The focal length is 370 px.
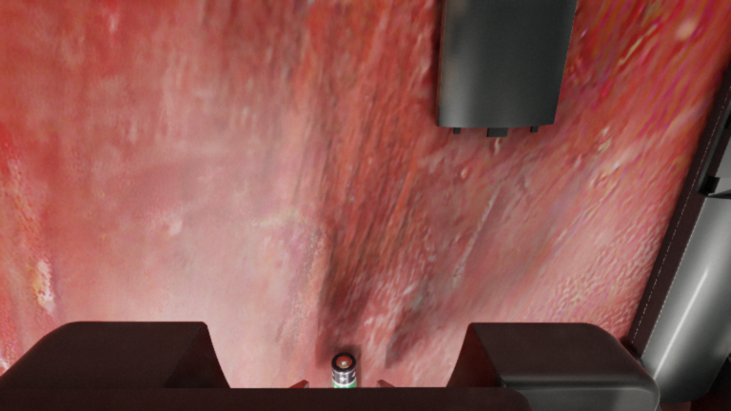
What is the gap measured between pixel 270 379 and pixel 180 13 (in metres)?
0.14

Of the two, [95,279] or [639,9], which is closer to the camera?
[639,9]

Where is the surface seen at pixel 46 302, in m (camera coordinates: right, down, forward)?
(-0.122, 0.037, 0.140)

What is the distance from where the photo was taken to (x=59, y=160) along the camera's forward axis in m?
0.12

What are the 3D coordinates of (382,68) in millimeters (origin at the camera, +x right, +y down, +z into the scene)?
(5, -41, 109)

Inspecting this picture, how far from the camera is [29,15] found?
10.0 centimetres

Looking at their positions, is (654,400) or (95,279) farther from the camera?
(95,279)

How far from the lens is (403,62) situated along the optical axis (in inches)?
4.27

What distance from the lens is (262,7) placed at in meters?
0.10

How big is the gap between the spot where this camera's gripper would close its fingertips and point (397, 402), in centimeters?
12.5

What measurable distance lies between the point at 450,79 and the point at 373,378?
12.8cm

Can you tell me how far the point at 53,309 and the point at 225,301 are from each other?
6.6 cm

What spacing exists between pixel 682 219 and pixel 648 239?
0.01m

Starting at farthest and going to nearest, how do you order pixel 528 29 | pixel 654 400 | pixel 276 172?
1. pixel 276 172
2. pixel 528 29
3. pixel 654 400

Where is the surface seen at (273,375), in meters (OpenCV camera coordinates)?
(-0.040, 0.074, 0.160)

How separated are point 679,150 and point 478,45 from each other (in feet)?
0.27

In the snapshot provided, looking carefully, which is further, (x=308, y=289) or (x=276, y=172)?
(x=308, y=289)

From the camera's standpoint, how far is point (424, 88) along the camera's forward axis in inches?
4.40

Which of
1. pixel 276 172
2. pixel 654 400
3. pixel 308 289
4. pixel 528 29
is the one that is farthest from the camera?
pixel 308 289

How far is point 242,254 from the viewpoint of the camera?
134 mm

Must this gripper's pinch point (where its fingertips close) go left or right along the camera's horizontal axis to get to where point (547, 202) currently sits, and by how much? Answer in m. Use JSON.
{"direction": "right", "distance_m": 0.073}

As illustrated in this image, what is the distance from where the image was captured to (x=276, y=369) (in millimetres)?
158

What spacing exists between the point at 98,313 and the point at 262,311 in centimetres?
6.3

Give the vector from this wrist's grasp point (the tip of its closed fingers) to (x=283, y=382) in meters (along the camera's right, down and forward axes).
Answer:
(-0.027, 0.004, 0.013)

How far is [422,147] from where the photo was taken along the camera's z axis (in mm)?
119

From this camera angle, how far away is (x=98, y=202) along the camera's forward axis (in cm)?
12.4
